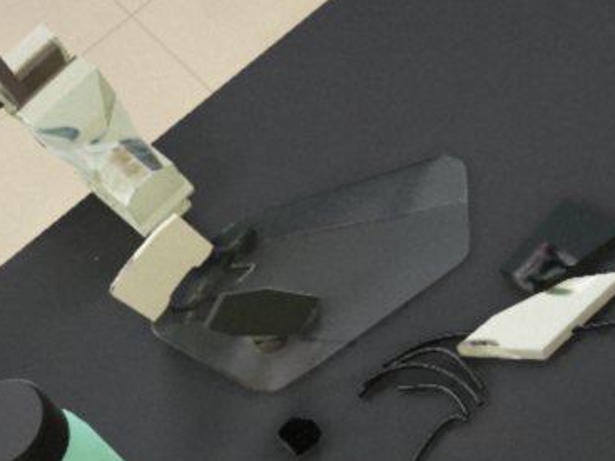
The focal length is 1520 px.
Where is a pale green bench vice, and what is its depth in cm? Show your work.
Location: (14, 84)
Endpoints: (4, 56), (188, 207)
Size in pixels = √((188 − 4)² + (207 − 56)²) = 238 px
Actual size ≈ 16.3 cm
Distance = focal length × actual size ÷ size in pixels = 1520 × 16.3 ÷ 238 = 104.1 cm
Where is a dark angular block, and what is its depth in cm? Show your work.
Location: (574, 233)
Endpoints: (529, 292), (598, 215)
Size in pixels = √((598 − 529)² + (292 − 215)²) = 103 px
Actual size ≈ 6.6 cm
Distance = focal length × actual size ÷ size in pixels = 1520 × 6.6 ÷ 103 = 97.4 cm
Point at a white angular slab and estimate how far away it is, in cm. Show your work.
Location: (530, 331)
Endpoints: (534, 295), (559, 346)
Size in pixels = √((559 − 534)² + (346 − 295)²) = 57 px
Actual size ≈ 3.5 cm
Distance = focal length × actual size ÷ size in pixels = 1520 × 3.5 ÷ 57 = 93.3 cm
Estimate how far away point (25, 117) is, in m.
1.011
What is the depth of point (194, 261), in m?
1.007
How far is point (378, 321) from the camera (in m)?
0.974
